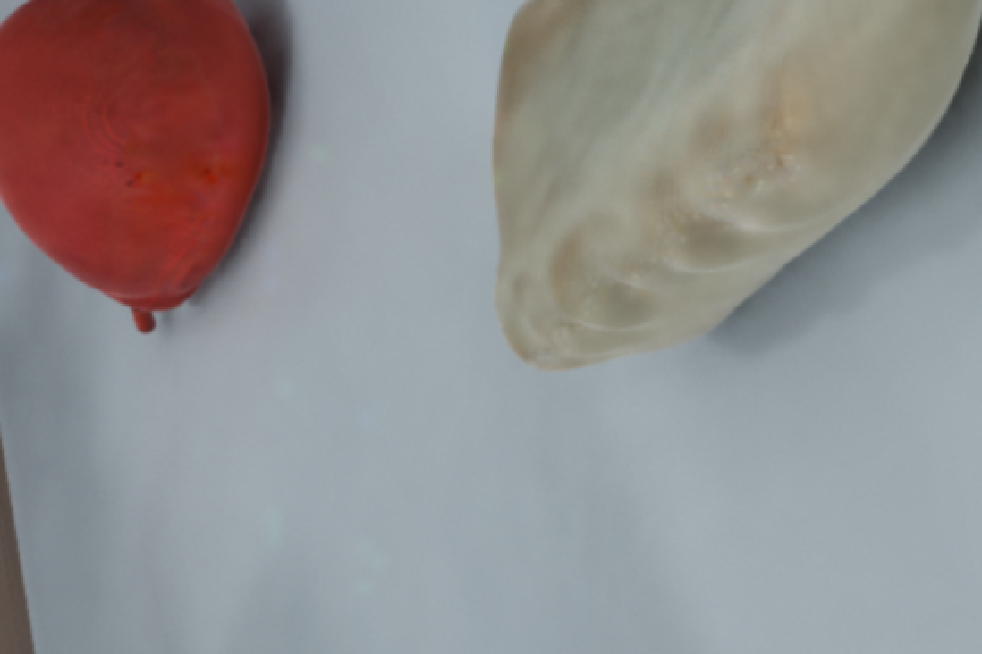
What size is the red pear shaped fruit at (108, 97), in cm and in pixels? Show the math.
Physical size ≈ 7.7 cm
Opposite edges: (18, 7), (239, 228)
Size in pixels = sqrt((239 - 18)^2 + (228 - 7)^2) = 313 px
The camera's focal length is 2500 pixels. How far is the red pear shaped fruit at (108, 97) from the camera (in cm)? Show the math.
Depth = focal length * physical size / size in pixels = 2500 * 7.7 / 313 = 61.5 cm
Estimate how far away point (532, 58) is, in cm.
39.0
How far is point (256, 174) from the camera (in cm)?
62.0
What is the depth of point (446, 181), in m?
0.520
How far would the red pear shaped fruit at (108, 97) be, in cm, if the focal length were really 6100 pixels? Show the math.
Depth = focal length * physical size / size in pixels = 6100 * 7.7 / 313 = 150.1 cm
